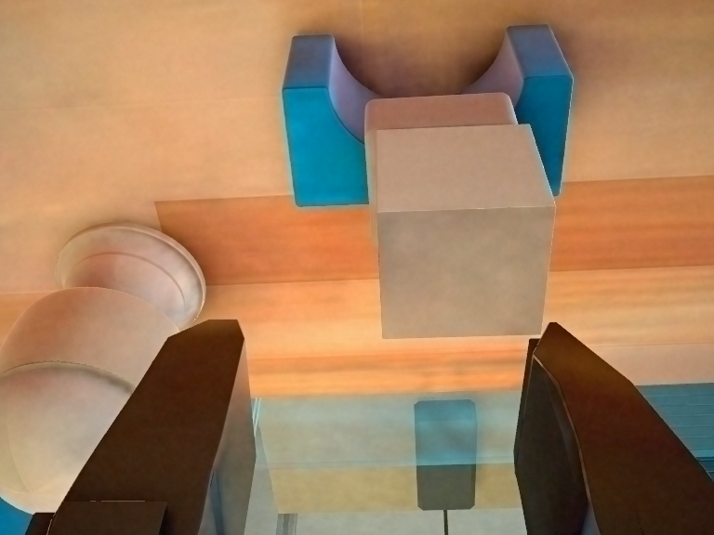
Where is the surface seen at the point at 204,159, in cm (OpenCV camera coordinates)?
(-4.0, -2.8, 21.1)

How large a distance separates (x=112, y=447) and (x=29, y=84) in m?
0.13

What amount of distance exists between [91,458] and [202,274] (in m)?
0.14

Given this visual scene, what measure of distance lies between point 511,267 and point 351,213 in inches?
3.43

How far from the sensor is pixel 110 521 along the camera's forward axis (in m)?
0.09

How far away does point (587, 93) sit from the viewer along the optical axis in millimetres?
197

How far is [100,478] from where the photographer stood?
9.2 centimetres

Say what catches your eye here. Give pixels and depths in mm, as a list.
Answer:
- wooden egg cup [96, 276]: 217 mm
- beige block [449, 250]: 138 mm
- small block [479, 113]: 158 mm

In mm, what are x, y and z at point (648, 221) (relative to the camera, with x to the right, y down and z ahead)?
(80, -13, 220)

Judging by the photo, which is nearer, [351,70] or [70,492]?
[70,492]

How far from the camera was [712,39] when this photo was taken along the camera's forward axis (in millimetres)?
188

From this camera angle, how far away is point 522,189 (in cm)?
13.6

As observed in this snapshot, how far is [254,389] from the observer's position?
26.5 cm

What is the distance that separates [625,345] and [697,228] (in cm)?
4.6

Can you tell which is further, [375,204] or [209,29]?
[209,29]

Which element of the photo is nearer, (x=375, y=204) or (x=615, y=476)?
(x=615, y=476)

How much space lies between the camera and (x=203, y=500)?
0.09 m

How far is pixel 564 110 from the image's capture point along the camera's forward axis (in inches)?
6.62
